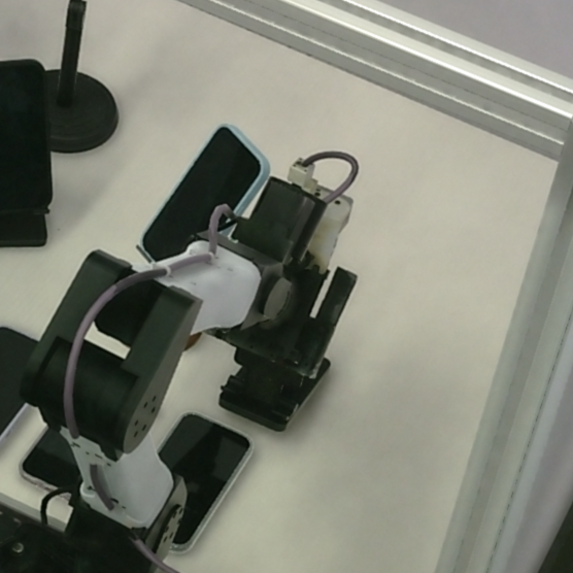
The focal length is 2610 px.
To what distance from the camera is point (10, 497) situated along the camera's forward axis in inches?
91.66

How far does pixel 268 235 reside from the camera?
218.7cm

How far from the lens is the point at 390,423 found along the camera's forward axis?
8.061 feet

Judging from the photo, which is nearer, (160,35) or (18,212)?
(18,212)

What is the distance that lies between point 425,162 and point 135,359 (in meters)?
0.866

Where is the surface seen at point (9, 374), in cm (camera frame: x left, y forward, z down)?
(25.6, 241.2, 8.2)

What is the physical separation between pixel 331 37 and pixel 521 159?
1357mm

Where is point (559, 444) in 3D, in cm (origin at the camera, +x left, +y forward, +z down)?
(-21.4, 204.8, 12.4)

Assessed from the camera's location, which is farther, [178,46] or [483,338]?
[178,46]

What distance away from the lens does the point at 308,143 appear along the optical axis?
2.711m

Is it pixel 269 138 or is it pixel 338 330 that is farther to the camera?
pixel 269 138

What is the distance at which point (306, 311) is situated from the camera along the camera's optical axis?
2299mm

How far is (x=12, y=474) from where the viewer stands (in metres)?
2.346

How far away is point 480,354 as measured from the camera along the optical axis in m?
2.537

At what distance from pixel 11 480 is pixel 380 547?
1.107ft

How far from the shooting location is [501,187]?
2709 mm

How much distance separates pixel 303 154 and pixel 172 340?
813mm

